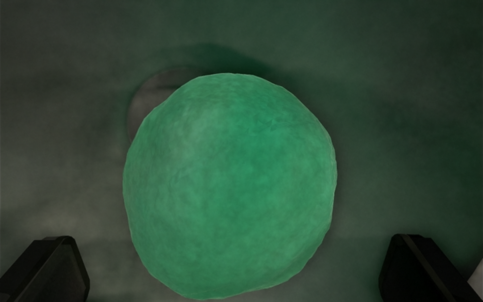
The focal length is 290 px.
**Question:** Determine if the end effector, advanced 7 cm along its pointing direction, would still be short of the spot at pixel <68, 150>. Write 1 for yes and 0 for no.
**Answer:** 0

**Question:** Determine if the end effector, advanced 3.9 cm along its pointing direction, would still be short of the spot at pixel <381, 146>. Write 1 for yes and 0 for no.
**Answer:** 0

**Question:** In gripper terms, how much left/right and up/down until the tool tip points at the spot at pixel <381, 146>?
**Answer:** Right 4.5 cm, then up 2.0 cm.

**Question:** How deep is the spot at pixel <393, 189> relative to the fingertips, in the gripper's pointing direction?
**Answer:** 1.0 cm.

**Question:** Which way in the onboard image, up or down, gets the tool pointing at the spot at pixel <68, 150>?
**Answer:** Up.

**Question:** how much sideways and how much vertical for the gripper to target the spot at pixel <393, 189>
**Answer:** Right 4.8 cm, then up 0.9 cm.

**Question:** Work out how far left or right the spot at pixel <68, 150> is from the claw.
**Answer:** Left 6.2 cm.

